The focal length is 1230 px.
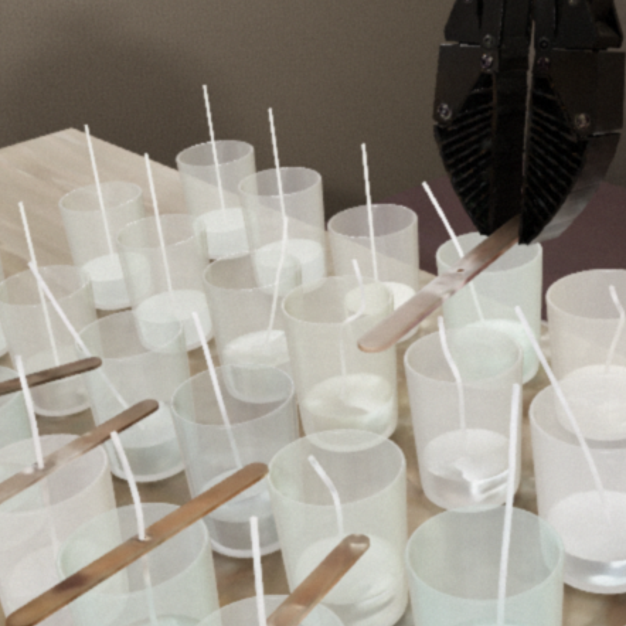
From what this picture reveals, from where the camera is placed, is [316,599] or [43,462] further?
[43,462]

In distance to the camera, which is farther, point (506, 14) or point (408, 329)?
point (506, 14)

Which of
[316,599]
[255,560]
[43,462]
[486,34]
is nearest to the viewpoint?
[255,560]

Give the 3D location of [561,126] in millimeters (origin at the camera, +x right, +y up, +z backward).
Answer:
(89, 67, -439)

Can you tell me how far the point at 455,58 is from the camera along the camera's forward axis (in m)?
0.454

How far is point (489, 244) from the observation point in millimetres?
448

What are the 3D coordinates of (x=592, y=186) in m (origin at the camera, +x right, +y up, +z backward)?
(0.103, 0.047, -0.452)

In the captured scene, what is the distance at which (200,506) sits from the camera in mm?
470

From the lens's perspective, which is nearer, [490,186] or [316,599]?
[316,599]

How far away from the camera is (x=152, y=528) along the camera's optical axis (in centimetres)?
46.0

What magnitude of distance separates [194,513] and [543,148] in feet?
0.615

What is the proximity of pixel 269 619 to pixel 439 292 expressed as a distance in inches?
4.85

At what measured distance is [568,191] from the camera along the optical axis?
0.437 m

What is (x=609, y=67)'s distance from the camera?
0.432m

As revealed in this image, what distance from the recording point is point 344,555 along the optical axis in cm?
43.7

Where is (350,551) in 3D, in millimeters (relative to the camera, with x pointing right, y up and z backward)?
(13, -85, -439)

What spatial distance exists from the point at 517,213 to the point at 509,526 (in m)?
0.119

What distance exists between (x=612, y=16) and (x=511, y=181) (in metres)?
0.070

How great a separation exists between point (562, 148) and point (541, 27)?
4.3 centimetres

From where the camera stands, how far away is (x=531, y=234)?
457 millimetres

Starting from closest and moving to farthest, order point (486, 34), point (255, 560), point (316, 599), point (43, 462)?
point (255, 560)
point (316, 599)
point (486, 34)
point (43, 462)

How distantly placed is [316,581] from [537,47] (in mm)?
203

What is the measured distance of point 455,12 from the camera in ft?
1.478
